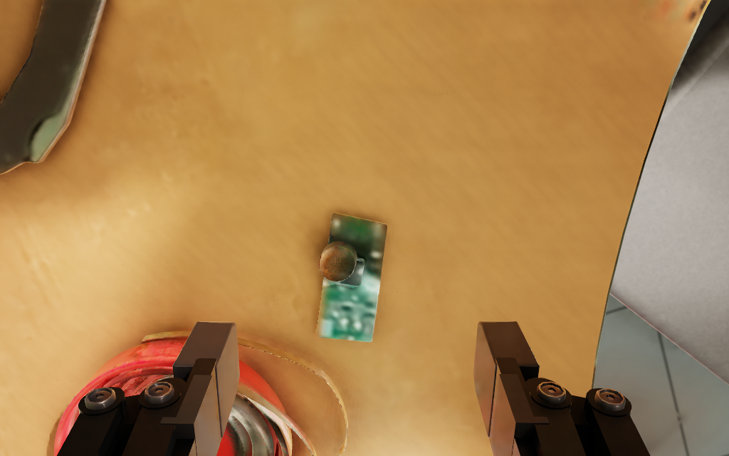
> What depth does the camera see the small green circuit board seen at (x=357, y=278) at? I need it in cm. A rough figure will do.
22 centimetres
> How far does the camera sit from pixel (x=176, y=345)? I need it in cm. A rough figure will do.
22 centimetres
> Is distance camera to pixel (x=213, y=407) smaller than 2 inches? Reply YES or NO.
NO
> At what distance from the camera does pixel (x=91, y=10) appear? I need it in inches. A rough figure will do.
8 inches
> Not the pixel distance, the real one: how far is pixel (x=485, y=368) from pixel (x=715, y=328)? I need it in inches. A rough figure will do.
28 inches
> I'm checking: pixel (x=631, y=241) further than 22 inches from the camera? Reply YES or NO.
YES
